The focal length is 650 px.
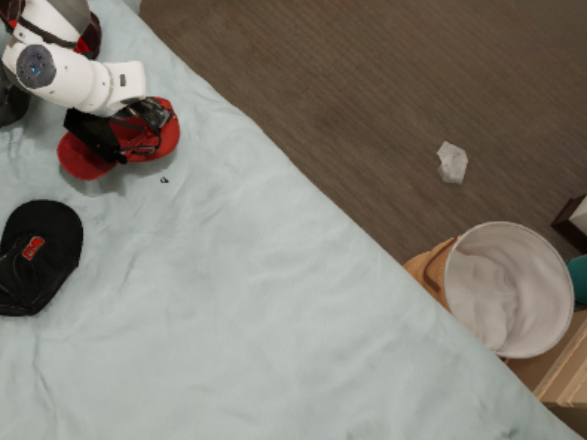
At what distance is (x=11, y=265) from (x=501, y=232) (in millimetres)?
1412

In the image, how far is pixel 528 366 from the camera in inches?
83.44

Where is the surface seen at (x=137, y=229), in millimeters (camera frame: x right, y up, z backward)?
(-329, -20, -1348)

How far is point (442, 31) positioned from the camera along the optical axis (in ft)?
8.525

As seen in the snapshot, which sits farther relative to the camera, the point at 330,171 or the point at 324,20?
the point at 324,20

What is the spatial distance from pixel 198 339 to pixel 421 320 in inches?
18.74

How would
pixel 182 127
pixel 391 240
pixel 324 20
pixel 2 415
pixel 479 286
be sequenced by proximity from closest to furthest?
pixel 2 415 < pixel 182 127 < pixel 479 286 < pixel 391 240 < pixel 324 20

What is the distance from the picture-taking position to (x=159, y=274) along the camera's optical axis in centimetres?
133.0

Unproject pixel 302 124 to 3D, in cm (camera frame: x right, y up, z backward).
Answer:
(3.1, 34.9, -236.6)

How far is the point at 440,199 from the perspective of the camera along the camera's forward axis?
7.898 ft

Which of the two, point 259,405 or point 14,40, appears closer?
point 14,40

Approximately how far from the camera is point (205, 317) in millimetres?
1329

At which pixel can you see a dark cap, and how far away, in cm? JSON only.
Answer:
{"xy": [28, 265], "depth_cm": 125.1}

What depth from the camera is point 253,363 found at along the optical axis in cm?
132.7

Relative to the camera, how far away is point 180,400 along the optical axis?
1276mm

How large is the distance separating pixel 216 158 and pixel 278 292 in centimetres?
32.1

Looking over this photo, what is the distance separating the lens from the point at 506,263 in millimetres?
2203

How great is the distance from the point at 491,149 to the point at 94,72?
1.822 m
